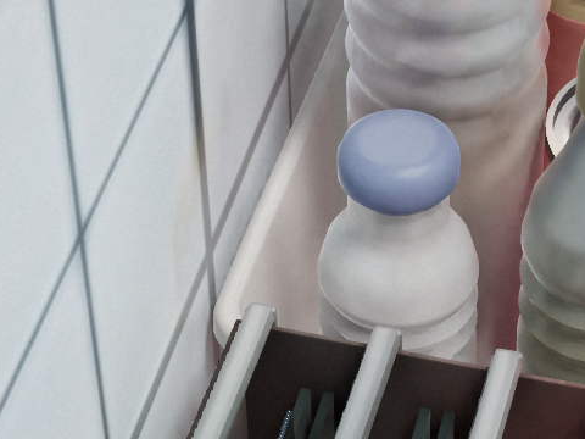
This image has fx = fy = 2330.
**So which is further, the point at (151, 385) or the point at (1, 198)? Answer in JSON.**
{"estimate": "point at (151, 385)"}

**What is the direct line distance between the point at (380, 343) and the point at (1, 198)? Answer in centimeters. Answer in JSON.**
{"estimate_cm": 18.9}

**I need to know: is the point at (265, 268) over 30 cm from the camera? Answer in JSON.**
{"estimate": true}

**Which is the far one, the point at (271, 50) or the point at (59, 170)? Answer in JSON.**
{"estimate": "point at (271, 50)"}

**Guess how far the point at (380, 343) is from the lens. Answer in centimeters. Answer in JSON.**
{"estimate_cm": 69.6}

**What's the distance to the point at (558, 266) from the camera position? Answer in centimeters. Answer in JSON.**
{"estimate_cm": 69.7}

